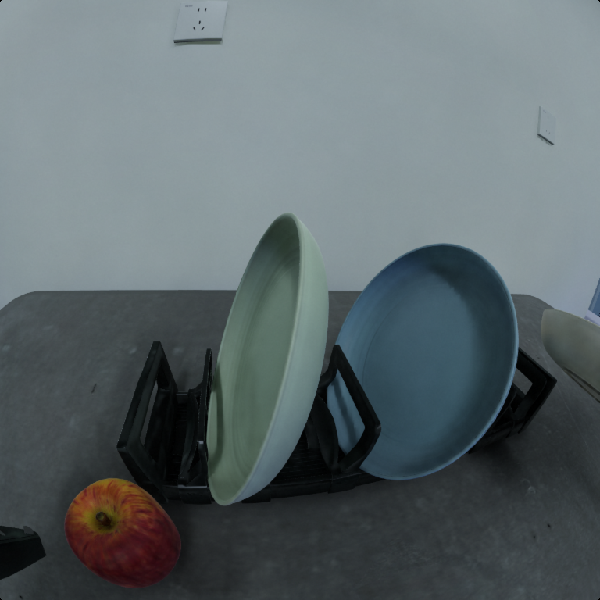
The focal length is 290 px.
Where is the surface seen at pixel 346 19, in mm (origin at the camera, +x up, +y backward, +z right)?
(504, -347, 84)

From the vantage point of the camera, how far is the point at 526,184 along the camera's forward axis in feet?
1.813

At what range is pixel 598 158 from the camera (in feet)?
1.800

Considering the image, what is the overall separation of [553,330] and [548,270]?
2.800 feet

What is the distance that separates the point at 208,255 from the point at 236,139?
0.690 feet

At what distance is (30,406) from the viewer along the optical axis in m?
0.210

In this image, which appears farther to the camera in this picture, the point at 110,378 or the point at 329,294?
the point at 329,294

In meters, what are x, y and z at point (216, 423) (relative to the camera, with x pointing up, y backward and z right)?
(-0.110, -0.238, -0.075)

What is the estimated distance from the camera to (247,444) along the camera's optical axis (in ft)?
0.622

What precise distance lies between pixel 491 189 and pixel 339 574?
28.93 inches

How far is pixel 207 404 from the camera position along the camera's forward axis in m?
0.197

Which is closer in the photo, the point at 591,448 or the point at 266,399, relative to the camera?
the point at 266,399

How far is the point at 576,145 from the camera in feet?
1.703

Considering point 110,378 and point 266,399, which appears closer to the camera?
point 266,399

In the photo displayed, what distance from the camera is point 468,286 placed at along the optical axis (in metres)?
0.207

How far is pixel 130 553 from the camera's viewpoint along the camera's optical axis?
3.50 inches

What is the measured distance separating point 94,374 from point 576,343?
44.5cm
